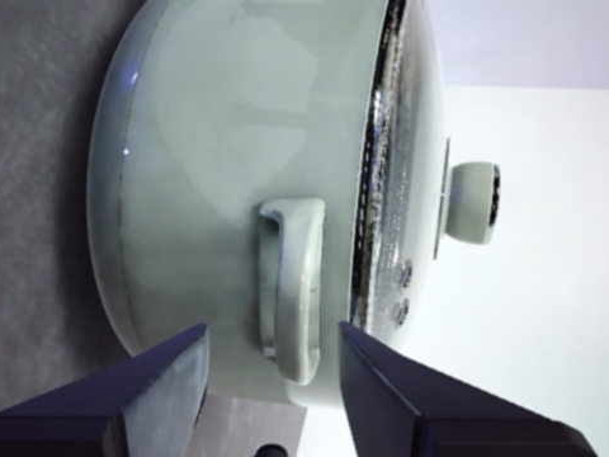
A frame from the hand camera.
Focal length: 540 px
<question>What's the spatial distance between the clear glass lid at (430, 207) and the surface at (105, 173)? [m] Answer in a sentence.</question>
<answer>The straight-line distance between the clear glass lid at (430, 207) and the surface at (105, 173) is 0.144 m.</answer>
<question>Camera distance of the clear glass lid at (430, 207)? [m] Answer in a sentence.</question>
<answer>From where the picture was taken, the clear glass lid at (430, 207) is about 0.251 m away.</answer>
<question>If I'm looking through this camera, how far away is the surface at (105, 173)? [m] Answer in a sentence.</question>
<answer>As far as I can tell, the surface at (105, 173) is 0.217 m from the camera.</answer>
<question>Estimate the real-world distance between the surface at (397, 57) and the surface at (170, 62). [m] Answer in a sentence.</question>
<answer>The surface at (397, 57) and the surface at (170, 62) are 0.091 m apart.</answer>
<question>Could you figure out which of the surface at (397, 57) and the surface at (594, 212) is farther away? Answer in a sentence.</question>
<answer>Comparing the surface at (594, 212) and the surface at (397, 57), the more distant object is the surface at (594, 212).</answer>
